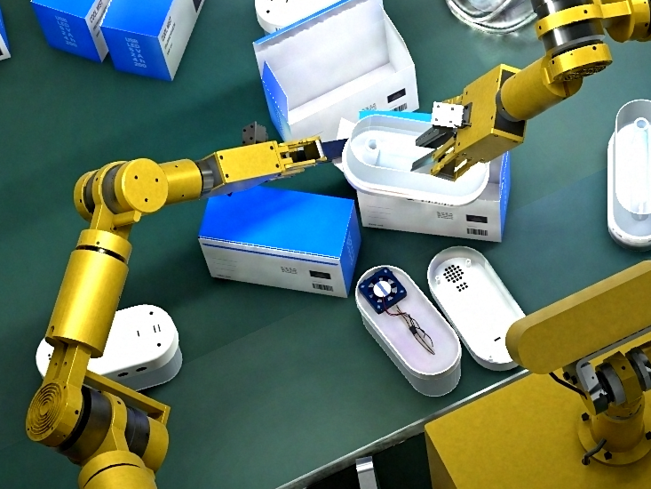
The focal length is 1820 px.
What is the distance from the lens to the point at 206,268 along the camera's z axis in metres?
2.431

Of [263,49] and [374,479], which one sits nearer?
[374,479]

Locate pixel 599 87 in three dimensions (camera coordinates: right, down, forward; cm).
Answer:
(37.5, -21.5, 249.8)

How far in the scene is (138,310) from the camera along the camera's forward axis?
7.580ft

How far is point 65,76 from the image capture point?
102.23 inches

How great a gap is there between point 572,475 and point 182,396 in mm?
826

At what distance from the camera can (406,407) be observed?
2.310m

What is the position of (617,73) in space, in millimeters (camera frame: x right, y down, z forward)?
(401, -235, 2506)

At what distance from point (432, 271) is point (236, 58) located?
44.5 cm

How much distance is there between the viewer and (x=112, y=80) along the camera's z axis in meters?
2.586

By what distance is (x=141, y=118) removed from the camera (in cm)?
255.1

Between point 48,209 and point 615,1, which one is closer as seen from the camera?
point 615,1

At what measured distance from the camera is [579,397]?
1.662 m

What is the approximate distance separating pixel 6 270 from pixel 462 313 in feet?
2.027

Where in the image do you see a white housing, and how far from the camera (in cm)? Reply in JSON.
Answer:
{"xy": [416, 368], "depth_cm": 226.5}

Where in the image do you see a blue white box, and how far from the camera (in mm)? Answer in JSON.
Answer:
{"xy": [271, 228], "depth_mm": 2322}

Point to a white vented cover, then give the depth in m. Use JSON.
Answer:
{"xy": [482, 301], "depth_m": 2.364}

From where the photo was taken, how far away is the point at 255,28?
2602mm

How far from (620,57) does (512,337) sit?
108.2cm

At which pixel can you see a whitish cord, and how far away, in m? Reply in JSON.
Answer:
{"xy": [466, 20], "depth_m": 2.561}

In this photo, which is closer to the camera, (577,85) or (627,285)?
(627,285)
